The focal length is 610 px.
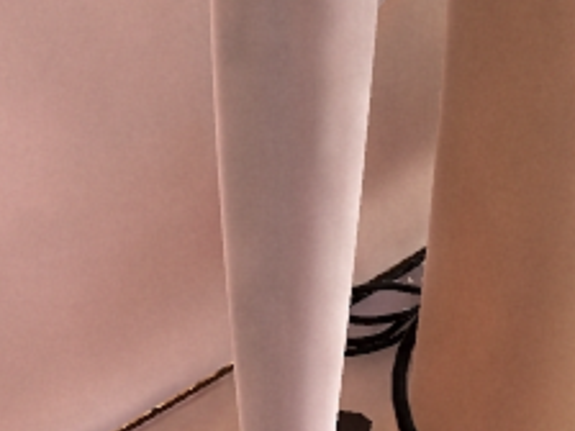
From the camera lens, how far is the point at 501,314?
0.366 m

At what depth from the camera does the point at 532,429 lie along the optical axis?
1.240 feet

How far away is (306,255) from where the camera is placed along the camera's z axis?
89 mm

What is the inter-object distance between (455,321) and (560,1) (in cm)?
24.2

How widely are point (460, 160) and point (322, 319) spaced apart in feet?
0.977

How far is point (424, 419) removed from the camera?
514mm

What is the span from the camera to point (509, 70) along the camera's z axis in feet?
0.988

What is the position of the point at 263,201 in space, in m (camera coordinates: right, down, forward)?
(-0.003, -0.002, 0.083)

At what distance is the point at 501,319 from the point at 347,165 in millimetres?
320

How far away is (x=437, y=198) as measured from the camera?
0.433m

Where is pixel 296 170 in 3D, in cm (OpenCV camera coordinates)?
(0.1, -0.6, 8.0)

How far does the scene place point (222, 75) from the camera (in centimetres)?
7.7

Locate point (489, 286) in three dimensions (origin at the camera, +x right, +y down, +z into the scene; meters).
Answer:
(0.127, 0.044, 0.370)

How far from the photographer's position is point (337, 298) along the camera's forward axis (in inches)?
3.87

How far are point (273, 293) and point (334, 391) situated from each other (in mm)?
34

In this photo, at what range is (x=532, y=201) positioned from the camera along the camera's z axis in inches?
12.38
